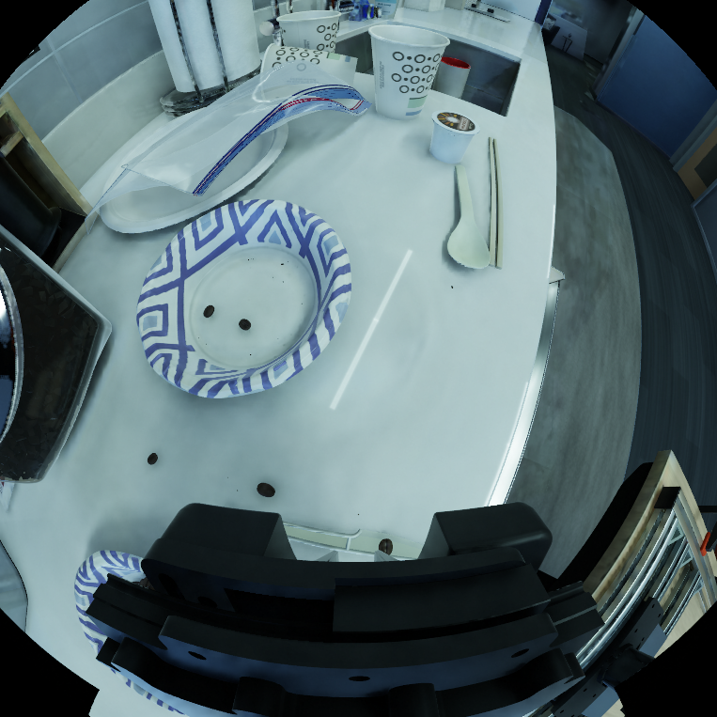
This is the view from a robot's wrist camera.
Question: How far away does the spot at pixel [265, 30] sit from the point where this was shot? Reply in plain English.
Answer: From where the picture was taken, the spot at pixel [265, 30] is about 31.9 cm away.

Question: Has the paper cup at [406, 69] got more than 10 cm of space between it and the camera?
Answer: Yes

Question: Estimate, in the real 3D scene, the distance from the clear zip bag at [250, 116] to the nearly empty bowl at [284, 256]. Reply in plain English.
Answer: The real-world distance between the clear zip bag at [250, 116] and the nearly empty bowl at [284, 256] is approximately 12.3 cm.

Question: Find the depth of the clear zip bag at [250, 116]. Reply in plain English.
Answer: The depth of the clear zip bag at [250, 116] is 18.1 cm.

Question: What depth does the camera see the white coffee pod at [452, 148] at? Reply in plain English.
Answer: The range from the camera to the white coffee pod at [452, 148] is 25.2 cm.

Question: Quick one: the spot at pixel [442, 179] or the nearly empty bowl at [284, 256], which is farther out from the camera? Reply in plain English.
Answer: Of the nearly empty bowl at [284, 256] and the spot at pixel [442, 179], the one sitting further away is the spot at pixel [442, 179].

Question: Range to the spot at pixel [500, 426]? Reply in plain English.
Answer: The camera is separated from the spot at pixel [500, 426] by 19.7 cm.

